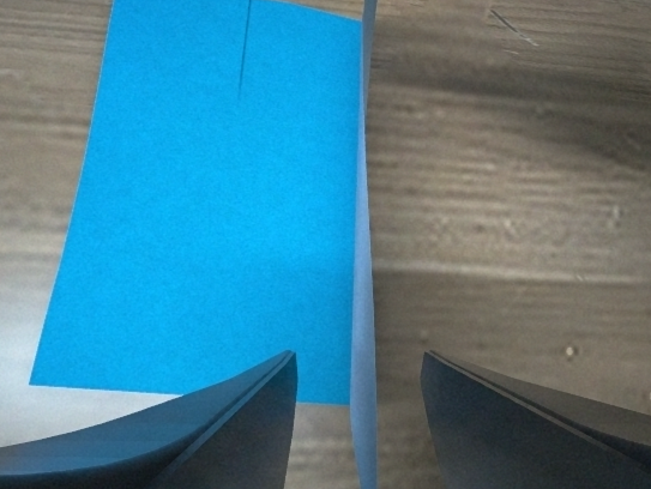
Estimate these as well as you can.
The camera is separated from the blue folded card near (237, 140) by 20.9 cm.
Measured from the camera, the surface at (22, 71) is 20.4 cm away.
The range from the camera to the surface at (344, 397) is 19.0 cm.
